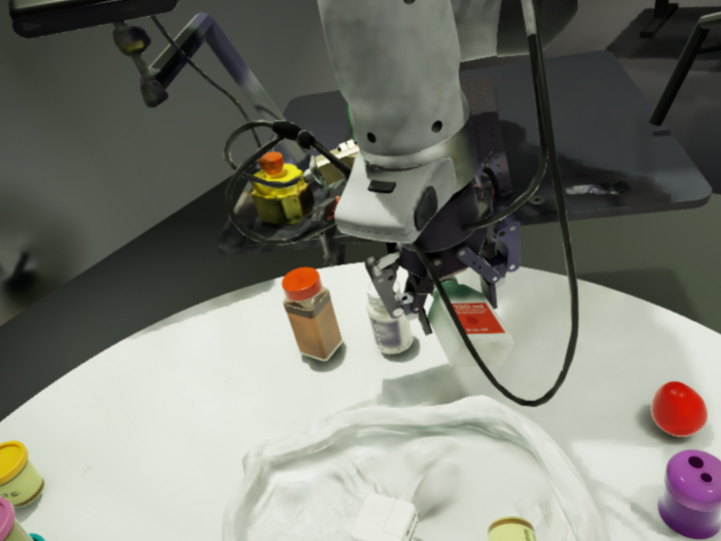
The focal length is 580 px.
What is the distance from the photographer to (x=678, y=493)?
0.430 metres

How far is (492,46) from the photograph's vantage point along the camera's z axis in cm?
43.5

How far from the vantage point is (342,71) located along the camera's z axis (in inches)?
14.91

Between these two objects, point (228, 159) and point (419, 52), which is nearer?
point (419, 52)

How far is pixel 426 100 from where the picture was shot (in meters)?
0.381

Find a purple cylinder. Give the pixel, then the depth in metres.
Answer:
(713,522), 0.438 metres

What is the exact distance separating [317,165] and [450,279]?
180 mm

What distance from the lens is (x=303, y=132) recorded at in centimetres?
45.3

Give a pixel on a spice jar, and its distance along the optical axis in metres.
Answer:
(321, 344), 0.670 metres

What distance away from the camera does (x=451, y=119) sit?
40.0 centimetres

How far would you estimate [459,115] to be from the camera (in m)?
0.404

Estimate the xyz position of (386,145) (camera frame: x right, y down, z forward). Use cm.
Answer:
(1.8, -8.7, 40.4)

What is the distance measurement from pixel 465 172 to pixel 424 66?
9.3 cm

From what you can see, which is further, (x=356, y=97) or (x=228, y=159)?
(x=228, y=159)

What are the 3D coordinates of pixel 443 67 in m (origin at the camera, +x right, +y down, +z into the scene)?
(0.053, -0.131, 0.372)

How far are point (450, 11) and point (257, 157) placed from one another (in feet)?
0.584

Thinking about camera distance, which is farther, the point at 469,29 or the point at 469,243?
the point at 469,243

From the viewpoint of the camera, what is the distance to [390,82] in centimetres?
36.7

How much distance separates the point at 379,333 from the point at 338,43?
0.367 metres
